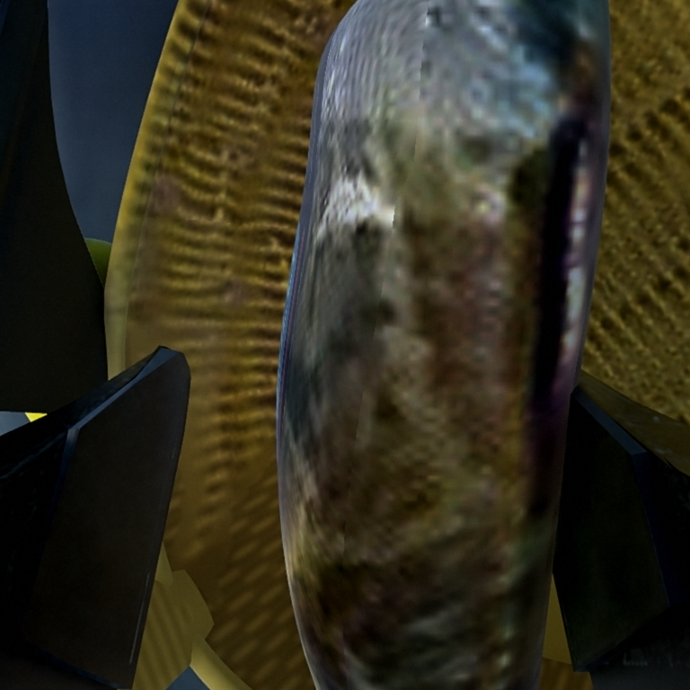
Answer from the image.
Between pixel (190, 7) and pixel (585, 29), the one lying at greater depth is pixel (190, 7).
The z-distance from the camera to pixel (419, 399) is 10.3 centimetres.
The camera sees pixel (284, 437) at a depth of 13.8 centimetres.
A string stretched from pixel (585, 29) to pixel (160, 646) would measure 17.5 centimetres.
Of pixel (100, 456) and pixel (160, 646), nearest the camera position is pixel (100, 456).
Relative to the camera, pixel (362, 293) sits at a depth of 10.5 centimetres.
